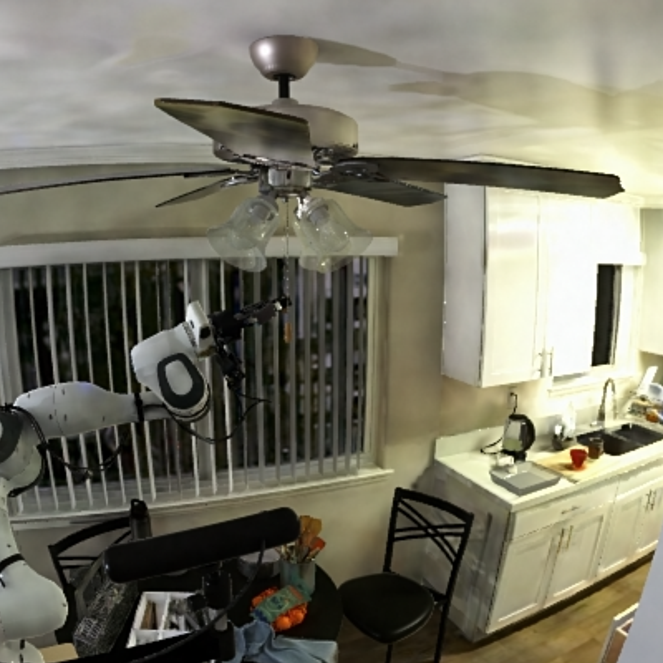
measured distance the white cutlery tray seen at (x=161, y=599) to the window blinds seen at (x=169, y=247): 135 cm.
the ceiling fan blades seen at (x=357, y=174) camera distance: 103 cm.
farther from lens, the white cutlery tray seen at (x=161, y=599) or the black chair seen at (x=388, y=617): The black chair.
